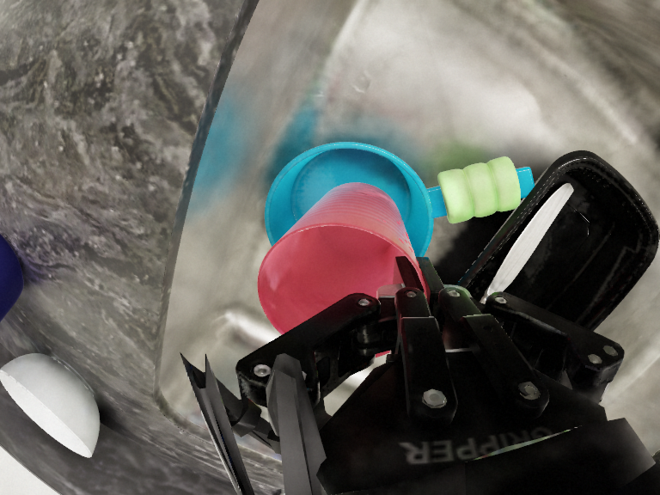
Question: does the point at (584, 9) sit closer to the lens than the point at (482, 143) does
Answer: Yep.

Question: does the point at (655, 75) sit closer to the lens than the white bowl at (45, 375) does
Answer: Yep.

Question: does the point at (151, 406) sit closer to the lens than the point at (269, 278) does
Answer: Nope.

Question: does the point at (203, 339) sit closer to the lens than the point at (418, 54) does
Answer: Nope.

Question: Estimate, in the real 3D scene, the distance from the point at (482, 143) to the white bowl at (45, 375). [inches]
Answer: Around 15.5 inches, point to point.

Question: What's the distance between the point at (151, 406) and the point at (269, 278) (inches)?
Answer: It's about 6.8 inches.

